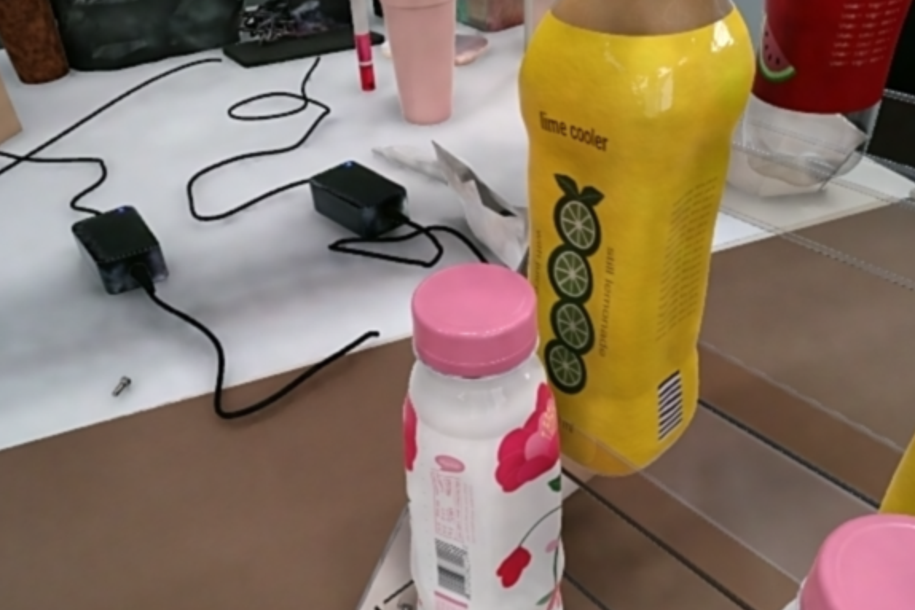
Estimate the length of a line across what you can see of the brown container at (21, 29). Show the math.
True span ≈ 6.9 cm
Edges: (1, 43), (55, 25)
Span in pixels = √((55 - 1)² + (43 - 25)²) = 57 px
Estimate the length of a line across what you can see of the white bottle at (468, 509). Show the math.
True span ≈ 5.5 cm
Edges: (410, 512), (560, 505)
Span in pixels = √((560 - 410)² + (512 - 505)²) = 150 px
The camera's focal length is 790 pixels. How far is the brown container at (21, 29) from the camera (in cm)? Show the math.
Distance = focal length · true span / span in pixels = 790 · 6.9 / 57 = 95.6 cm
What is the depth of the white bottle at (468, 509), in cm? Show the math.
Distance = focal length · true span / span in pixels = 790 · 5.5 / 150 = 29.0 cm
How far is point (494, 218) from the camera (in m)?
0.604
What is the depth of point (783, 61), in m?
0.281
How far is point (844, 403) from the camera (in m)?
0.480
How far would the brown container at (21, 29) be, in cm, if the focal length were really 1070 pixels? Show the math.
Distance = focal length · true span / span in pixels = 1070 · 6.9 / 57 = 129.5 cm
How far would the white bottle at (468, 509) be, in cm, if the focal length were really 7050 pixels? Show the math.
Distance = focal length · true span / span in pixels = 7050 · 5.5 / 150 = 258.5 cm
